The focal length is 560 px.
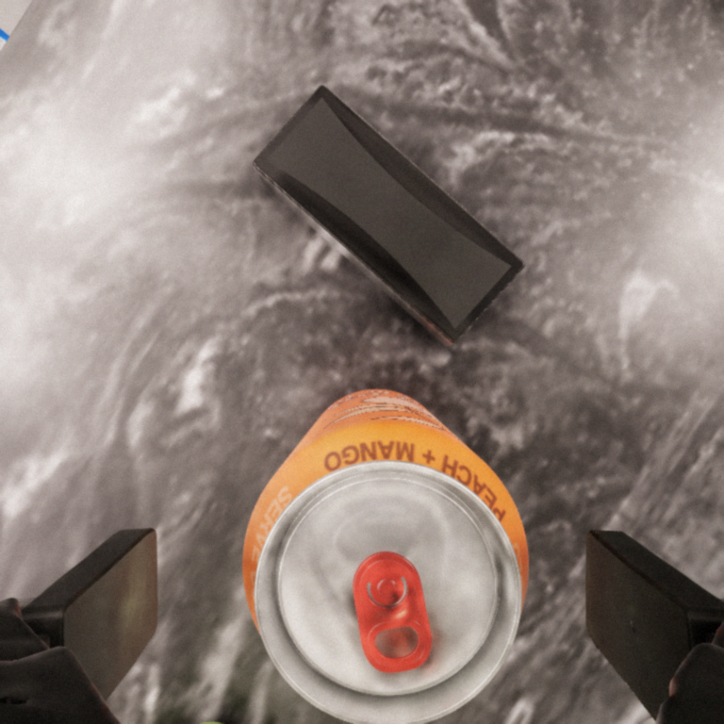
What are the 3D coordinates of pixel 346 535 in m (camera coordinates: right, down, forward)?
(-0.003, 0.036, 0.118)

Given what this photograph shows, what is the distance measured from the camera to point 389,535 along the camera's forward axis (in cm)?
11.8

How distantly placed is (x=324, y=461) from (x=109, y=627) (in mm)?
50

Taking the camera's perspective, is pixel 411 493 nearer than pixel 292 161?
Yes

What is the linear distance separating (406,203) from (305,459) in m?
0.15

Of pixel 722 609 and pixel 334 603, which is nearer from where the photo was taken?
pixel 722 609

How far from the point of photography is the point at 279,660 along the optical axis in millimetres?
115

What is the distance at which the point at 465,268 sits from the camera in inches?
9.43

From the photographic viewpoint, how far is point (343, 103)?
240 millimetres

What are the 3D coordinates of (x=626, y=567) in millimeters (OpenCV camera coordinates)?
(44, 34, 94)

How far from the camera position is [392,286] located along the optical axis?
0.788ft

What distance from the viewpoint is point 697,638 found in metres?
0.08

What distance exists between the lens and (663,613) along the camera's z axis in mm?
84

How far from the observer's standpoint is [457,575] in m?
0.12

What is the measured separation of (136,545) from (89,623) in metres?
0.02

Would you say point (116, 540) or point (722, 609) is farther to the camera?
point (116, 540)

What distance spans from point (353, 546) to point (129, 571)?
4.3cm
